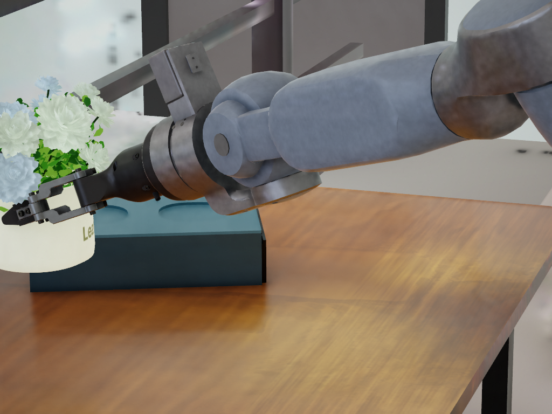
Which one is deeper in the image, the surface at 62,203 or the surface at 402,145? Reply in plain English. The farther one is the surface at 62,203.
From where the camera stands, is the surface at 93,251 or the surface at 315,122 closer? Reply in plain English. That's the surface at 315,122.
How far do you reckon the surface at 489,409 is from the surface at 402,145 in m? Reply in plain English. Around 0.92 m, point to point.
For the log: distance between the surface at 62,203 and the surface at 93,251 in m? Reply in plain English. It comes to 0.07 m.
Give me the depth of the surface at 206,264. (in m) Reply in plain English. Its depth is about 1.93 m.
